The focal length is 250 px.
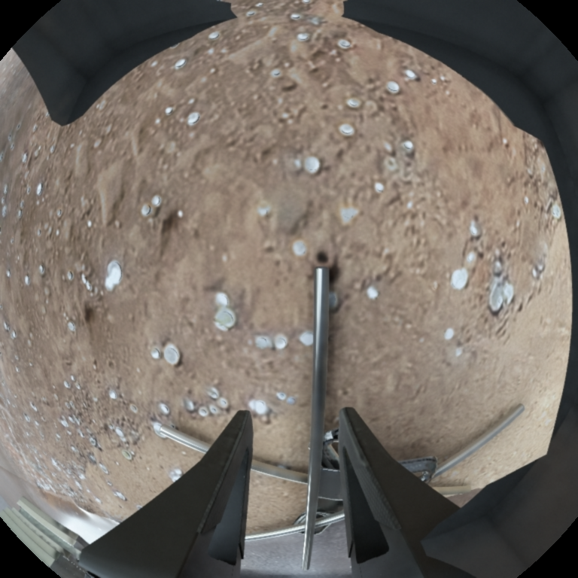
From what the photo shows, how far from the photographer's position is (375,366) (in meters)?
0.13

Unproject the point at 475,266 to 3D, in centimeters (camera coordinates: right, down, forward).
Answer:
(10.9, -1.3, 12.0)

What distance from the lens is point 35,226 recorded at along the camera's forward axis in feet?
0.42

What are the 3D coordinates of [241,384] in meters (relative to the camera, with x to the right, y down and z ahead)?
(-0.027, 0.055, 0.136)

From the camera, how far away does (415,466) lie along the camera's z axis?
0.380ft

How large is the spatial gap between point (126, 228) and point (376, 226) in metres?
0.14

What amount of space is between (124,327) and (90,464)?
0.665 ft

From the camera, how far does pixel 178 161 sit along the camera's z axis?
11.9 cm

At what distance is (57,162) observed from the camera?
0.393 ft

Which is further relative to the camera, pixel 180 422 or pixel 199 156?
pixel 180 422

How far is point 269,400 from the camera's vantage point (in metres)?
0.14

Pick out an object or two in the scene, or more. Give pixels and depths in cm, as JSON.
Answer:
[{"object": "metal rod", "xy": [328, 479], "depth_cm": 12.1}]

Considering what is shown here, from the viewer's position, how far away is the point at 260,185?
12.0cm

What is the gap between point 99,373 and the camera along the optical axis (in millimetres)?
147

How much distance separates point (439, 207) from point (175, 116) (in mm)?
159

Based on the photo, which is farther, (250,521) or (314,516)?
(250,521)

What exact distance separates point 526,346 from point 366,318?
0.13m
